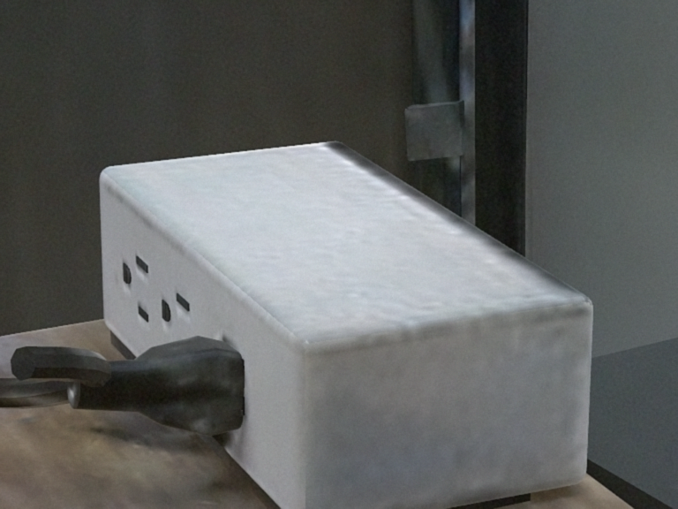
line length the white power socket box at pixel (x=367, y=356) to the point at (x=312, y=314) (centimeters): 1.6
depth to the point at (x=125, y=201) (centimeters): 55.1
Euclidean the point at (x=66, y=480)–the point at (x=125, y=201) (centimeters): 8.0
